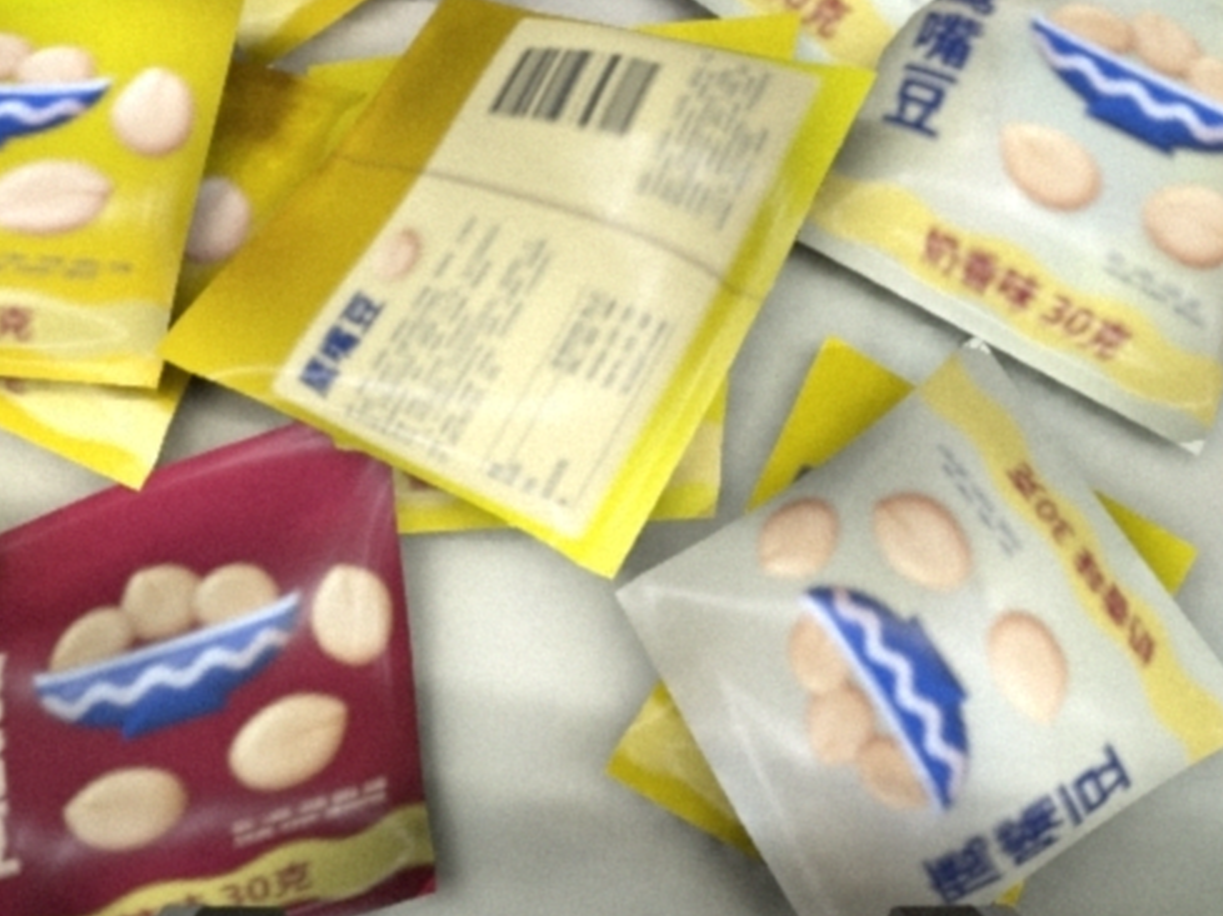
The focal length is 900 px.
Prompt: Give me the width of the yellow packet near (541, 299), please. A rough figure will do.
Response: That'd be about 10 cm.

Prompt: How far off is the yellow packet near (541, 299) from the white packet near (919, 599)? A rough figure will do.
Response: Around 10 cm.

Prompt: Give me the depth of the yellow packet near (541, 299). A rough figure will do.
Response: About 18 cm from the camera.

